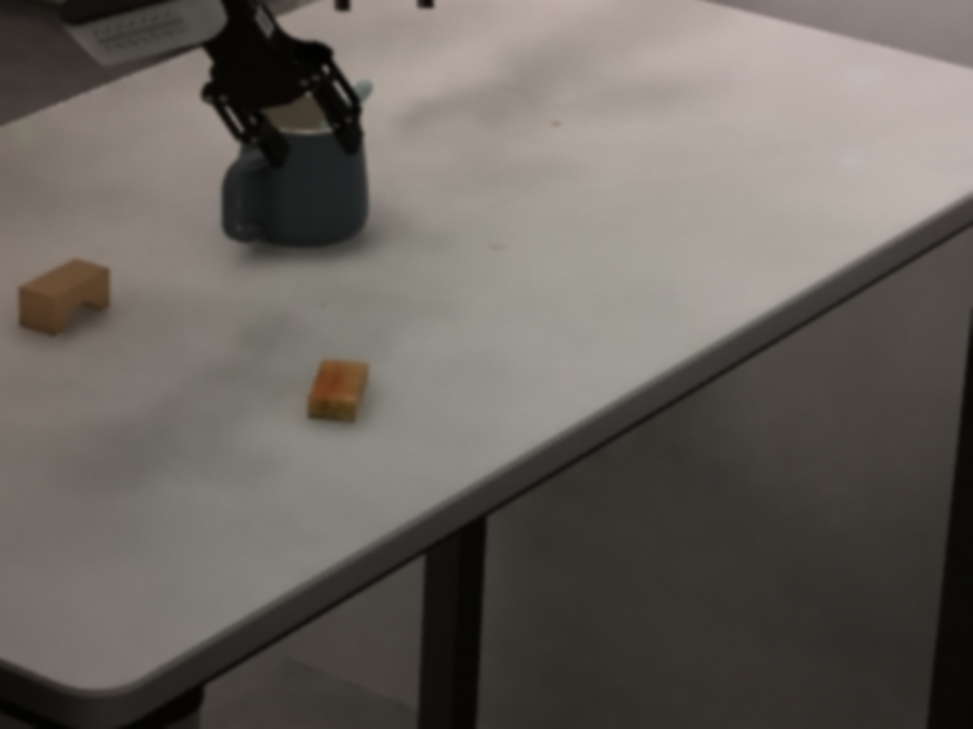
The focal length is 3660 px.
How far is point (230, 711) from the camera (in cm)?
338.8
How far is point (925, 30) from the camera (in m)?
2.837
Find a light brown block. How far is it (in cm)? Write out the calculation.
Location: (64, 296)
Edges: (19, 320), (109, 275)
Size in pixels = sqrt((109 - 19)^2 + (320 - 275)^2) = 101 px
True size ≈ 6.6 cm
Depth = focal length * true size / size in pixels = 3660 * 6.6 / 101 = 239.2 cm
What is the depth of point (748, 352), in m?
2.373
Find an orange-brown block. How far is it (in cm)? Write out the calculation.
Location: (338, 384)
Edges: (312, 388), (363, 393)
Size in pixels = sqrt((363 - 312)^2 + (393 - 388)^2) = 51 px
True size ≈ 3.2 cm
Depth = focal length * true size / size in pixels = 3660 * 3.2 / 51 = 229.6 cm
